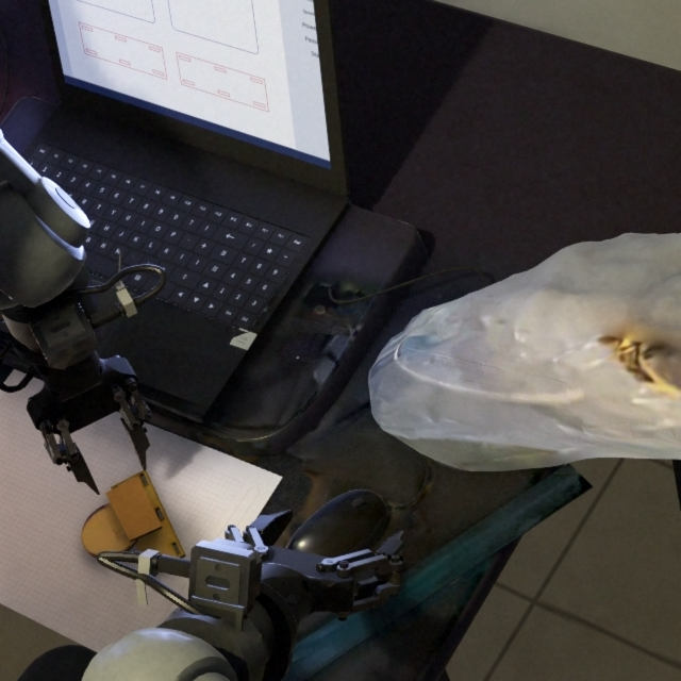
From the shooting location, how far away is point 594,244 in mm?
1730

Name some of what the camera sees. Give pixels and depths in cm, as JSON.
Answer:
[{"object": "laptop stand", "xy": [273, 387], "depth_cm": 178.2}, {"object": "round wooden disc", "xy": [93, 536], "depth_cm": 175.2}, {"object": "translucent white plastic bag", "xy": [455, 367], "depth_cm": 169.5}, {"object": "teal flat strip", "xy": [552, 501], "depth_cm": 167.4}]

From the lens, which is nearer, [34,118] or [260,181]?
[260,181]

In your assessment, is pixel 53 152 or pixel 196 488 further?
pixel 53 152

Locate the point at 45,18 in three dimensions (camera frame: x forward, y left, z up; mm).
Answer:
(1963, 290, 316)

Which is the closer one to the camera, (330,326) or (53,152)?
(330,326)

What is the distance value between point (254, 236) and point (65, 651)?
680 mm

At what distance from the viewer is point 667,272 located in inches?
66.53

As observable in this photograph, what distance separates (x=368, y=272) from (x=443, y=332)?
5.36 inches

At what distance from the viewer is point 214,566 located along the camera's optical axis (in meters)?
1.27

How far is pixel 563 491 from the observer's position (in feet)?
5.50

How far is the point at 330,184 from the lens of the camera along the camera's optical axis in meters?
1.86

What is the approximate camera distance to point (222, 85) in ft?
6.13

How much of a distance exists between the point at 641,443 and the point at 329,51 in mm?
443

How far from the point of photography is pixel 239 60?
6.018 ft

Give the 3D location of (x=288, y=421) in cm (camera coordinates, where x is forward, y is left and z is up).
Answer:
(175.7, 4.5, -7.2)

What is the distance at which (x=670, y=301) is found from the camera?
5.427ft

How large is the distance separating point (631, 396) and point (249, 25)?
0.49m
